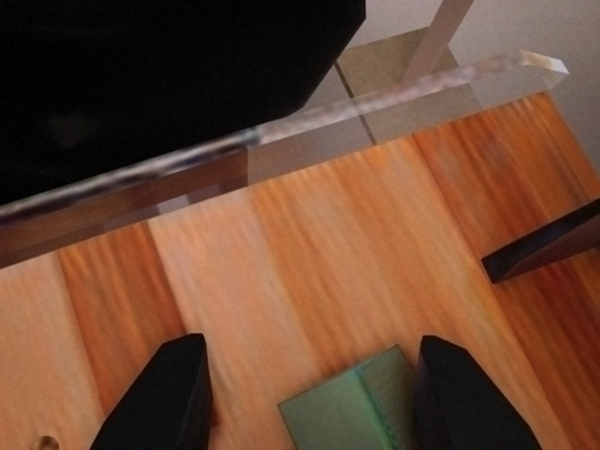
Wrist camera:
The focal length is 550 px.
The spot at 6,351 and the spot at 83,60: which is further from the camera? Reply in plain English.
That's the spot at 83,60.

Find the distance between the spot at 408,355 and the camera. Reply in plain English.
16.3cm.

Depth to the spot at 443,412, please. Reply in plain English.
Approximately 11.2cm.

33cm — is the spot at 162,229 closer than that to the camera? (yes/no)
yes

